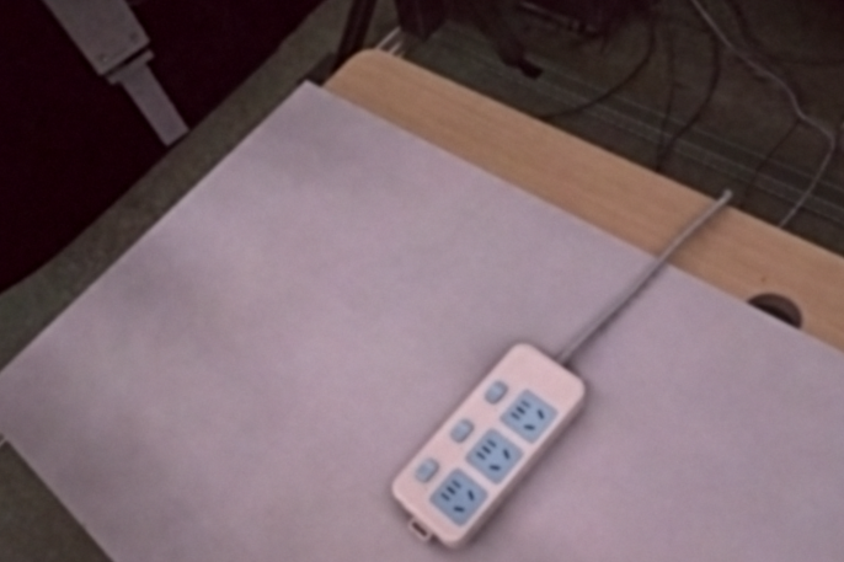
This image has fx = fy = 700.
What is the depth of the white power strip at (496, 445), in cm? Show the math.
Physical size ≈ 7.2 cm
Edges: (456, 410), (527, 471)
Size in pixels = sqrt((527 - 456)^2 + (471 - 410)^2) = 94 px
Distance from the camera = focal length * physical size / size in pixels = 700 * 7.2 / 94 = 53.6 cm
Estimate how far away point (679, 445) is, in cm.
54.0
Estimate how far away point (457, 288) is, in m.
0.64
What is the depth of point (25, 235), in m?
1.56
